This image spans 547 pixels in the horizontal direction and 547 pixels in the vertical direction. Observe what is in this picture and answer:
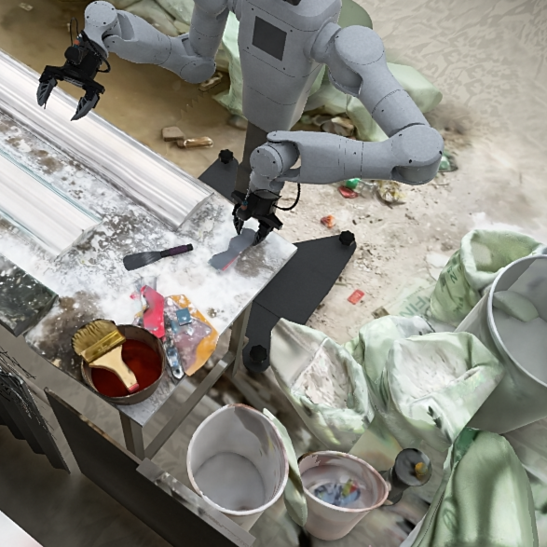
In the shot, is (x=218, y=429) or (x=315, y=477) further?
(x=315, y=477)

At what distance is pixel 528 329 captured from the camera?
90.36 inches

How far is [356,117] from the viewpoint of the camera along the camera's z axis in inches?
115.37

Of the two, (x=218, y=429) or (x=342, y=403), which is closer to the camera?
(x=218, y=429)

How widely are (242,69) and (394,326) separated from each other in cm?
105.6

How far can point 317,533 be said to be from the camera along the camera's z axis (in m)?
2.049

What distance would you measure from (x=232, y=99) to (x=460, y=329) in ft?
4.856

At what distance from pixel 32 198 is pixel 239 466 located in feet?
3.099

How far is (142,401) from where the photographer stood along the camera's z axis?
1410 millimetres

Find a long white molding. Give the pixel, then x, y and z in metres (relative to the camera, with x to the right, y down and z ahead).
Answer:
[65, 224], at (-0.509, -0.121, 1.599)

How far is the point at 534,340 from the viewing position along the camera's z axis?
7.461 ft

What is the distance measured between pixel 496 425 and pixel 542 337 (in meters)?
0.352

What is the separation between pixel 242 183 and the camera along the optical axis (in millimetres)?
2063

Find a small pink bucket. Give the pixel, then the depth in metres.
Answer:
(350, 498), 1.970 metres

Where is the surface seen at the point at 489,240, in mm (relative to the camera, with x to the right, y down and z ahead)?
(787, -119, 2380)

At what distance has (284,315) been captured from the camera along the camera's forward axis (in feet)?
7.954

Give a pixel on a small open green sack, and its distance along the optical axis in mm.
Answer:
(323, 401), 1918 mm

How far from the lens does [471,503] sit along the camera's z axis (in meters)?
1.812

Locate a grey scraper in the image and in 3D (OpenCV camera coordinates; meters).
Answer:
(239, 240), at (-0.087, -0.082, 1.648)

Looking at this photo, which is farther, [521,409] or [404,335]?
[404,335]

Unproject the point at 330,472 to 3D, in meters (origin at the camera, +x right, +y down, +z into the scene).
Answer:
(0.175, 0.614, 2.002)
